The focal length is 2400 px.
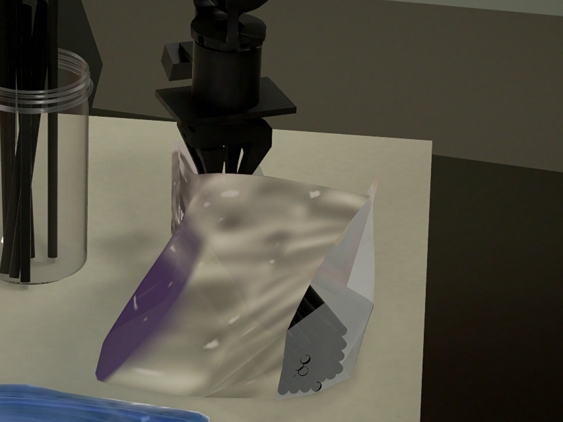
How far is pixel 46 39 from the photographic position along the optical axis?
6.607ft

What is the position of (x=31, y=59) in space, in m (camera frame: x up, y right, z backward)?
(0.127, -0.209, -2.009)

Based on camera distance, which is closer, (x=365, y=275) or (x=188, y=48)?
(x=365, y=275)

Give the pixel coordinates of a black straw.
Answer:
(53, 49)

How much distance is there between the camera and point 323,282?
201.6 cm

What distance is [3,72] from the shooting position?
2.01 m

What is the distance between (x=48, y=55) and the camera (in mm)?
2015

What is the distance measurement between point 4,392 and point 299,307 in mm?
253

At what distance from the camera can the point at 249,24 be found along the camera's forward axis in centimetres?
198.1

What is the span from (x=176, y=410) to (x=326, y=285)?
0.24 metres

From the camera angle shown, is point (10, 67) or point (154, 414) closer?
point (154, 414)

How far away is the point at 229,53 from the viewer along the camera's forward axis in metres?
1.96

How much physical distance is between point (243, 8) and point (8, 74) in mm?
220

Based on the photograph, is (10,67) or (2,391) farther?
(10,67)

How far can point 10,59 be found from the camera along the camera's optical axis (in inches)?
79.16

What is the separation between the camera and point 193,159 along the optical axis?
6.680 ft

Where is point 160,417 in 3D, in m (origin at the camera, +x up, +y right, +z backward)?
(-0.155, -0.091, -1.802)

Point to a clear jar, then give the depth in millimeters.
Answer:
[22,205], 1985 millimeters

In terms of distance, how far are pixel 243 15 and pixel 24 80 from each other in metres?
0.19
